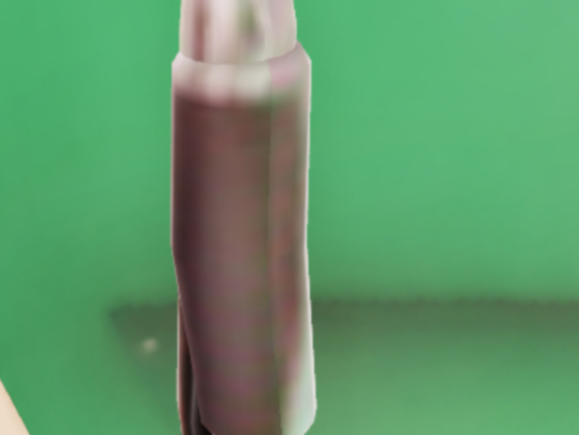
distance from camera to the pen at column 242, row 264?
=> About 83 millimetres.
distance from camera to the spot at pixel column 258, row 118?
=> About 77 millimetres.
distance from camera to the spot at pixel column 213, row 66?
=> About 76 millimetres.
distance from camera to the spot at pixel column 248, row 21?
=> About 75 millimetres.
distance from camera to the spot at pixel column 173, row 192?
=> About 84 millimetres.
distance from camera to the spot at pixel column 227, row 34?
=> About 75 millimetres.
